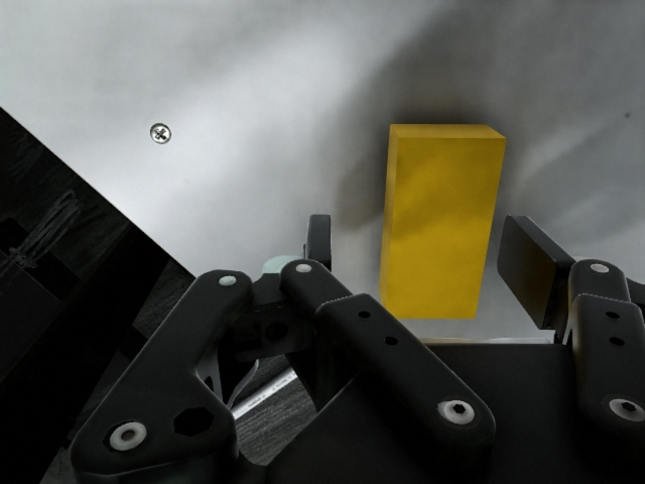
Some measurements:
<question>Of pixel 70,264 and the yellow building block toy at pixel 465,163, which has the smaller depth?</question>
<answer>the yellow building block toy at pixel 465,163</answer>
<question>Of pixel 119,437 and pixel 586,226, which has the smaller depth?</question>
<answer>pixel 119,437</answer>
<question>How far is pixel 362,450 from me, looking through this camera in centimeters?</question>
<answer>7.2 cm</answer>
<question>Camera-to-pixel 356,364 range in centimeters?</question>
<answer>8.7 cm</answer>
